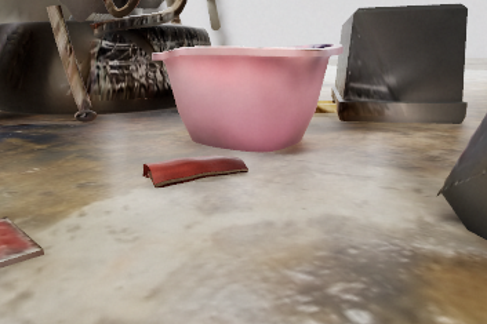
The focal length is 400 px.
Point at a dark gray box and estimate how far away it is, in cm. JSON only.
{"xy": [421, 79], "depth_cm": 65.9}
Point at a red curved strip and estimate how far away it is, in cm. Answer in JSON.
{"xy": [173, 175], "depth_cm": 36.8}
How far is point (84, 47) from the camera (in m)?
0.767
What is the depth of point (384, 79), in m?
0.673
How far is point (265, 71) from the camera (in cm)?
43.7
